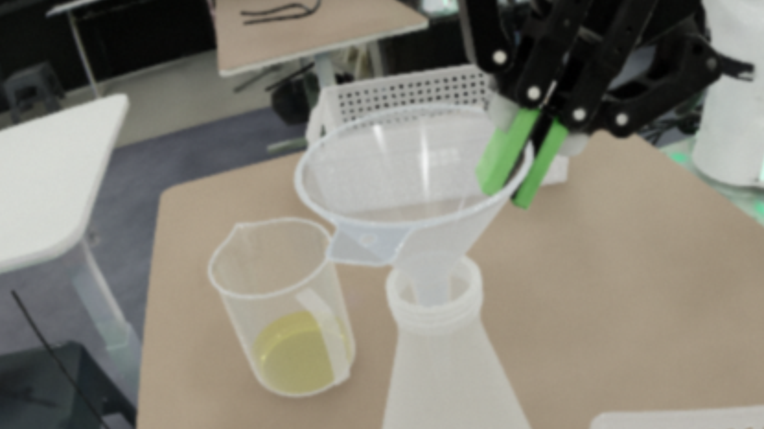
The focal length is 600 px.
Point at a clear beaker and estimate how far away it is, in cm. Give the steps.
Position in the image: (288, 277)
Endpoints: (262, 223), (301, 395)
Size in the image = sqrt((301 - 262)^2 + (395 - 223)^2) = 176 px
Actual size: about 13.7 cm
Depth = focal length * actual size / size in the image = 600 * 13.7 / 176 = 46.7 cm
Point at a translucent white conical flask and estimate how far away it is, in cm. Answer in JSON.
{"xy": [444, 422], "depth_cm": 28.5}
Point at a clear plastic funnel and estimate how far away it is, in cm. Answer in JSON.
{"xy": [402, 155], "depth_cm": 28.8}
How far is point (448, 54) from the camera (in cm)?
171.1
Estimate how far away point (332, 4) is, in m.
2.03
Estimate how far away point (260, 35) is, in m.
1.81
